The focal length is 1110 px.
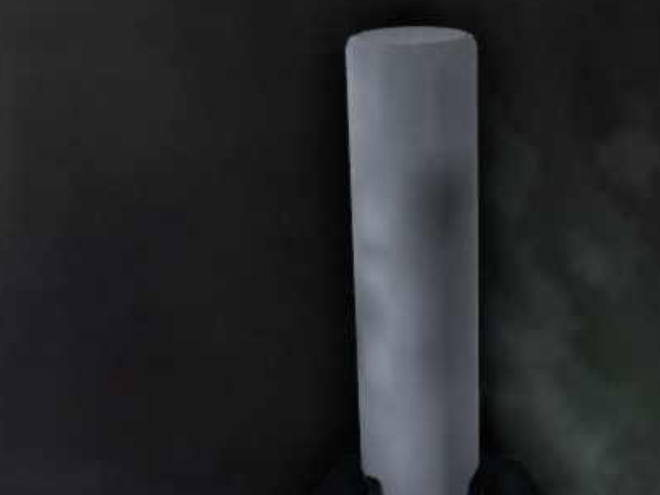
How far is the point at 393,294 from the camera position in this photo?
8.5cm

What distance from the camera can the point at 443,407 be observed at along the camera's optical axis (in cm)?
8.8

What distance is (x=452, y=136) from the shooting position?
0.081 meters

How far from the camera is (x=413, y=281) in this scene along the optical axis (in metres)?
0.084

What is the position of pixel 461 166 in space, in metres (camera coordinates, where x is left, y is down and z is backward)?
(-0.010, -0.006, -0.082)

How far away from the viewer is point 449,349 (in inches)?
3.40

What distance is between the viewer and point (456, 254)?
0.084 metres

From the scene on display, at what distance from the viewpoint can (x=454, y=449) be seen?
89 millimetres

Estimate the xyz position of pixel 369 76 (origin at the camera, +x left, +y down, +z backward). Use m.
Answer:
(-0.003, -0.012, -0.080)

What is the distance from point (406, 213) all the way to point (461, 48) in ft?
0.042

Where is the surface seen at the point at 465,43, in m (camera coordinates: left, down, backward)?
(-0.010, -0.015, -0.080)

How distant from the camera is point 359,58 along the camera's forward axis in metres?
0.080

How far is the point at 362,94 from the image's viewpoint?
0.266ft
